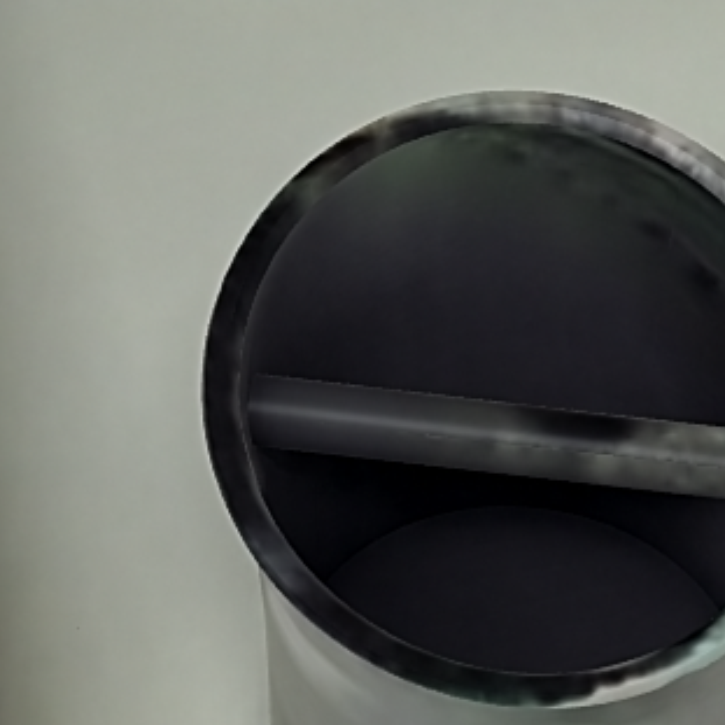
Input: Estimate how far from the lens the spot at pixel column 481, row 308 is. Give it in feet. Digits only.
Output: 4.8
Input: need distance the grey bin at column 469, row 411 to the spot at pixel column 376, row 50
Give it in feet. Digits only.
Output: 1.0
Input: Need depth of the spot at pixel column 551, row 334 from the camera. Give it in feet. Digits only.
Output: 4.8
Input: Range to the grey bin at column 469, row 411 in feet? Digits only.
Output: 4.5
